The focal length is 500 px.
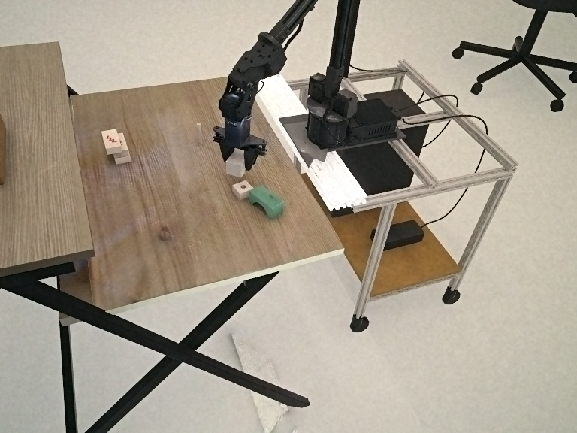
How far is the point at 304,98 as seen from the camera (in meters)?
1.372

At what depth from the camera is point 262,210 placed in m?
0.916

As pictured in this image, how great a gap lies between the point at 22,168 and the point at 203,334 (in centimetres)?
40.0

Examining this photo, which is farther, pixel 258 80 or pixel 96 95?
pixel 96 95

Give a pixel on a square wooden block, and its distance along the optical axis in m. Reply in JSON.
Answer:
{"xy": [241, 192], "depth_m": 0.922}

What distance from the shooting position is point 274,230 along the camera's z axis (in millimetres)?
880

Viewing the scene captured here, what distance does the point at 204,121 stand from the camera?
3.643ft

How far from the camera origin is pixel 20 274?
2.078 ft

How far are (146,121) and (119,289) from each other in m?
0.463

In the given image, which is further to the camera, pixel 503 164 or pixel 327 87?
pixel 503 164

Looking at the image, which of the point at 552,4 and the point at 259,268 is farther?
the point at 552,4

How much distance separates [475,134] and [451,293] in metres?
0.469

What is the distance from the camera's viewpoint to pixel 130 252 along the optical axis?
2.699ft

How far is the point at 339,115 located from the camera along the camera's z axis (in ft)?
3.367

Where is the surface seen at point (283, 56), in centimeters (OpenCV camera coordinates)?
(-0.8, -25.6, 79.2)

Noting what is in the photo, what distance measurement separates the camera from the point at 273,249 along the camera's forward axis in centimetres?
84.8

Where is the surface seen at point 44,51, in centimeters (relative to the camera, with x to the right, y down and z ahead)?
(-50.4, -34.1, 102.5)

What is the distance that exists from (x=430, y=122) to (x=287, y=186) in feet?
1.619
